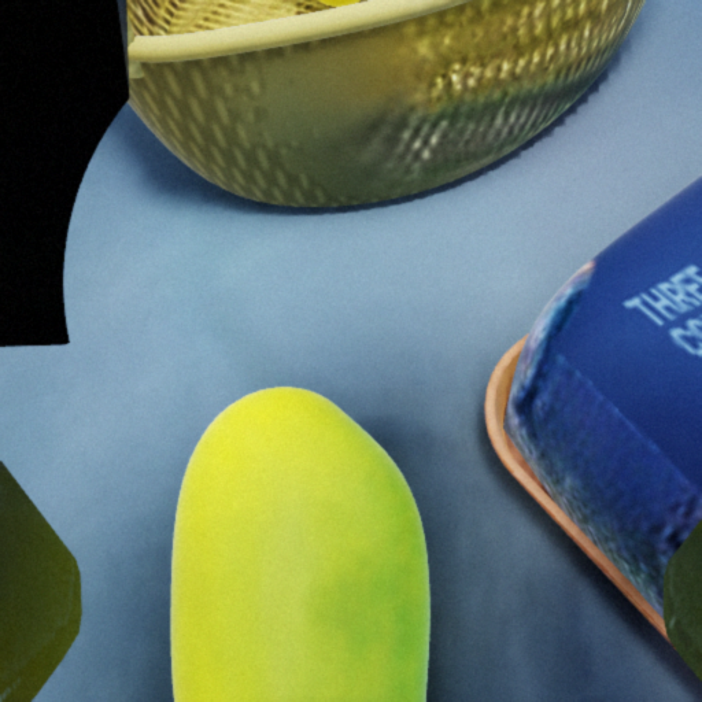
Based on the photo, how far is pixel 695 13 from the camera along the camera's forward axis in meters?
0.29

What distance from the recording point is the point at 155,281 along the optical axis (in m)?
0.25

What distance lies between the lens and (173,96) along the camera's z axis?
0.21m

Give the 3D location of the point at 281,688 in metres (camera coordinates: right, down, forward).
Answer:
(-0.014, 0.066, 0.132)

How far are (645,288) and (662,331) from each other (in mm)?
13

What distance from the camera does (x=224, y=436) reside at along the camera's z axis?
162 millimetres

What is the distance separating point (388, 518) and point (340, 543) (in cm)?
1.4

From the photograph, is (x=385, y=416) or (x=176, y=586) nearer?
(x=176, y=586)

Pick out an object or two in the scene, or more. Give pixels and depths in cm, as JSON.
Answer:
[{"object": "yellow mango", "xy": [298, 524], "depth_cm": 14.5}, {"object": "orange tray", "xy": [503, 376], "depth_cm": 20.3}]

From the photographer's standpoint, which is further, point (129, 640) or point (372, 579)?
point (129, 640)

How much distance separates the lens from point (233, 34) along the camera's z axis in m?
0.19

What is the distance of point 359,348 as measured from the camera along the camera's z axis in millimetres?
228

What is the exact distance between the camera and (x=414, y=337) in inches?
8.97

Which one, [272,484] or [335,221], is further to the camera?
[335,221]

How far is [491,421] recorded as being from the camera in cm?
19.4

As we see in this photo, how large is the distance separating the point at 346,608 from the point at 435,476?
0.07 m

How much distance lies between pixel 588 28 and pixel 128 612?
0.24m

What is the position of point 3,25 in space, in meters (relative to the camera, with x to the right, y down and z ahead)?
(-0.008, -0.008, 0.016)
